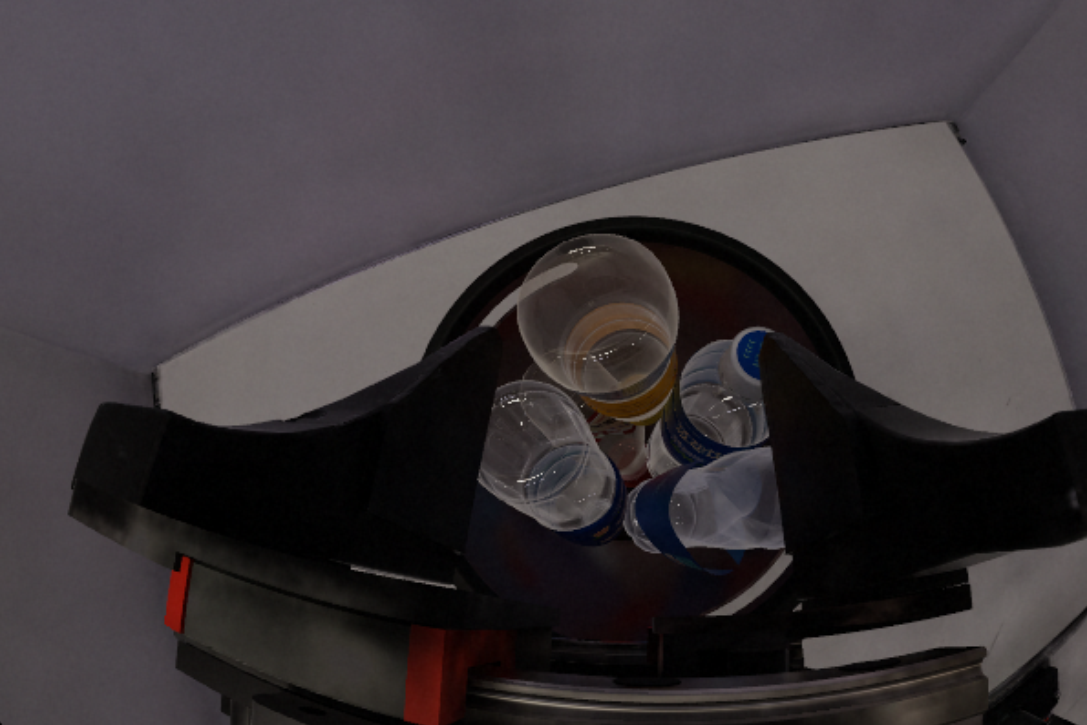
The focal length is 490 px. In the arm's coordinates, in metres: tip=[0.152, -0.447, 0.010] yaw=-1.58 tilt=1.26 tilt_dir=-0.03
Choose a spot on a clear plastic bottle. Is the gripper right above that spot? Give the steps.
Clear plastic bottle: pixel (574, 291)
Where the gripper would land: (623, 358)
Gap right in the picture ≈ -0.020 m
Gap up in the picture ≈ 0.030 m
Picture right, in the arm's axes = (cos(yaw), sin(yaw)) = (cos(-1.58), sin(-1.58)) = (-0.009, -1.000)
Picture up, in the arm's axes = (-sin(yaw), cos(yaw)) = (1.000, -0.009)
Move = gap right × picture right + gap up × picture up = -0.020 × (-0.009, -1.000) + 0.030 × (1.000, -0.009) = (0.030, 0.020) m
New position = tip + move = (0.152, -0.447) + (0.030, 0.020) = (0.182, -0.427) m
Distance to move = √(0.030² + 0.020²) = 0.036 m
Lined up (within 0.02 m)? 0.036 ≥ 0.02, so no
